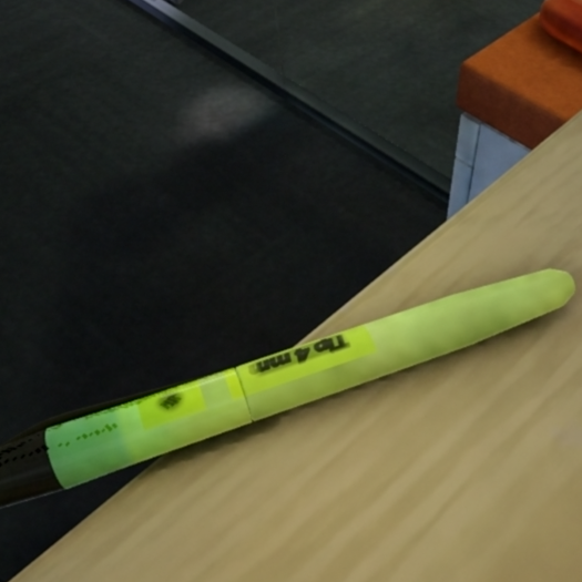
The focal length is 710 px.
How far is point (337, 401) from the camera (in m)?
0.163
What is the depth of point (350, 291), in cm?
108.6
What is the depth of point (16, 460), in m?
0.139
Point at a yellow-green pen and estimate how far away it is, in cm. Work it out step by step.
Position in the image: (310, 380)
Edges: (244, 394), (573, 284)
Size in pixels = √((573 - 244)² + (394 - 284)²) = 347 px
Real size ≈ 8.2 cm
Distance = focal length × real size / size in pixels = 710 × 8.2 / 347 = 16.8 cm
